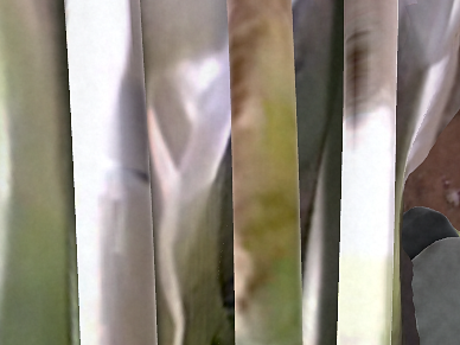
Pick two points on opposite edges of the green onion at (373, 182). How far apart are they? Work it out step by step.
True size ≈ 1.8 cm
Endpoints: (341, 182), (394, 183)
Apparent size = √((394 − 341)² + (183 − 182)²) = 53 px
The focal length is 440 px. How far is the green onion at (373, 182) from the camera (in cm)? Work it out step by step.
Distance = focal length × true size ÷ apparent size = 440 × 1.8 ÷ 53 = 14.9 cm
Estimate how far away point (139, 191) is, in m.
0.111
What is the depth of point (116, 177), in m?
0.107
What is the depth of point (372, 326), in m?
0.141
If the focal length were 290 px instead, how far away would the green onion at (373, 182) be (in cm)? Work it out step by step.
Distance = focal length × true size ÷ apparent size = 290 × 1.8 ÷ 53 = 9.8 cm
